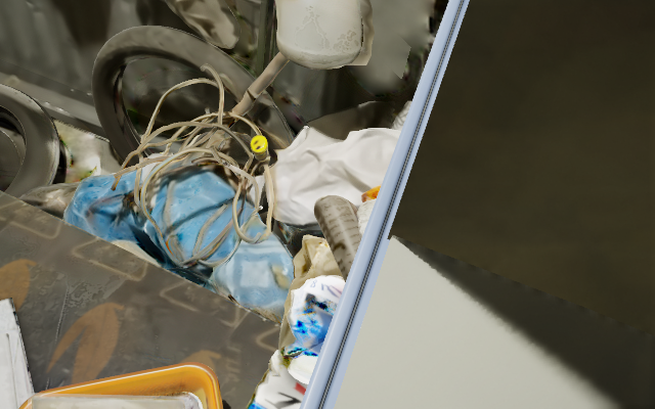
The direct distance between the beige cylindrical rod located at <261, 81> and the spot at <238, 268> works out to 1.2ft.
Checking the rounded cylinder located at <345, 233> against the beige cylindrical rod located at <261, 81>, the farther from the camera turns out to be the beige cylindrical rod.
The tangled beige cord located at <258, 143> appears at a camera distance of 4.4ft.
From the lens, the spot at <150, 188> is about 4.8ft away.
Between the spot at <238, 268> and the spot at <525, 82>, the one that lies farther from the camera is the spot at <238, 268>.
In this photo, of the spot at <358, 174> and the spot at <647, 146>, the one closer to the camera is the spot at <647, 146>.
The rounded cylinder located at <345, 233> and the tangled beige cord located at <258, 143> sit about 3.0ft from each other.
